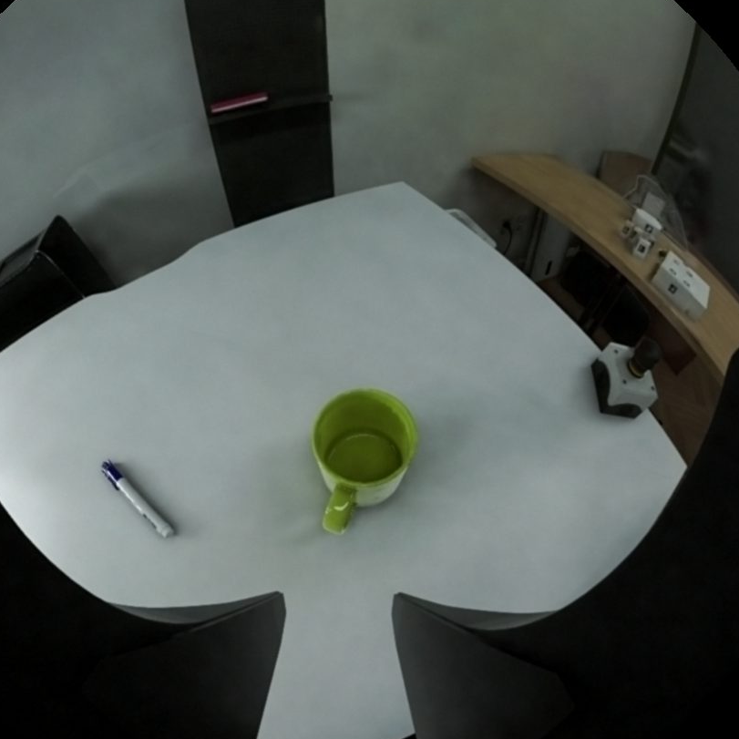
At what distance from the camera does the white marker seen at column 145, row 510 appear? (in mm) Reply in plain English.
It's about 303mm away.
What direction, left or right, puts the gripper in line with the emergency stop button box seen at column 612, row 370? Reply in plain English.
From what I can see, right.
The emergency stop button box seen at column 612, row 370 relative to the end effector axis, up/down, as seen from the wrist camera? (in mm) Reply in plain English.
Moving 25mm up aligns it.
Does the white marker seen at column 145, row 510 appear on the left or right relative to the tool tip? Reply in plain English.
Easy: left.
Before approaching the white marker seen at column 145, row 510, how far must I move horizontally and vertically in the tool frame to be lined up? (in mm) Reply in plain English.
Go 215mm left and 116mm down.
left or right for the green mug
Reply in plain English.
Confirmed: right.
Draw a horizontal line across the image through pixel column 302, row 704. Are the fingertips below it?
No.
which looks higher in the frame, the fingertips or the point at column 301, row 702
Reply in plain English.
In the frame, the fingertips appear higher than the point at column 301, row 702.
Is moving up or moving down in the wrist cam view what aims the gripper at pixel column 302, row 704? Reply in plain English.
Should be down.
